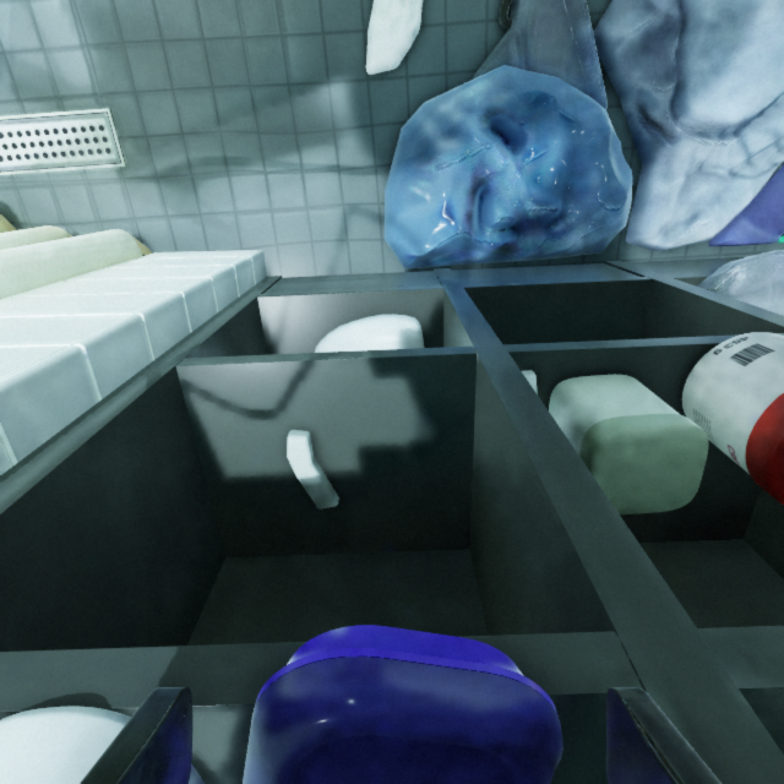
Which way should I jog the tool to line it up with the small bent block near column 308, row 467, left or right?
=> Left.
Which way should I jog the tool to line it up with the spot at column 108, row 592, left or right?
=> Left.
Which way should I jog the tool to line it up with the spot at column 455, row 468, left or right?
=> Right.
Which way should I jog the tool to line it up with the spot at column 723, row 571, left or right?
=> Right.
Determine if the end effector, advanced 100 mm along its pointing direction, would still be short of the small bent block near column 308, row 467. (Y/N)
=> Y.
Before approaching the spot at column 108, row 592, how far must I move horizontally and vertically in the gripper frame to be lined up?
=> Left: 16.4 cm, then down: 4.9 cm.
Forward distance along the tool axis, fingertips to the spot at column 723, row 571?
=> 28.2 cm.
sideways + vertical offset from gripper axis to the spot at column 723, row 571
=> Right: 28.4 cm, then down: 9.2 cm.
